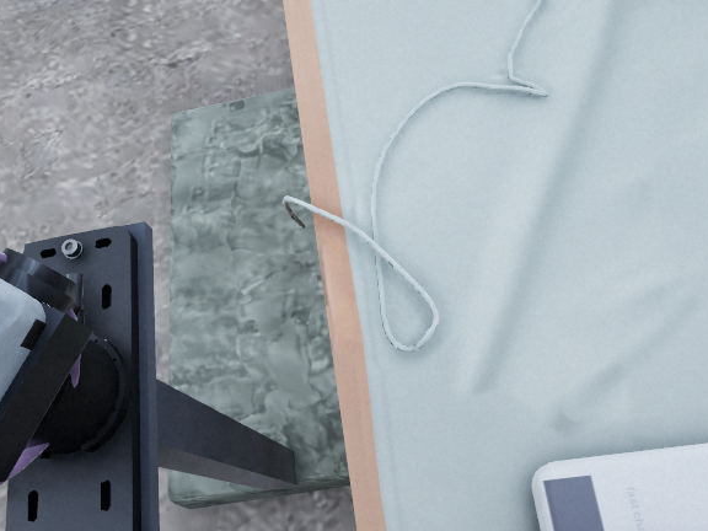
Prompt: The spot at (374,420) or the spot at (338,128), farther from camera?
Response: spot at (338,128)

Prompt: I need to know which is nearer the camera, the spot at (295,322) or the white cable @ (537,89).
Response: white cable @ (537,89)

Prompt: Could you check if the spot at (153,31) is closer to the camera than 0.93 m? (Y/N)
Response: N

Prompt: Can you see whether the spot at (466,159) or the spot at (187,255) is farther from the camera?
Response: spot at (187,255)

Prompt: Give me the range from the camera to the spot at (529,65). (in m) No need to be exact.
Response: 0.42

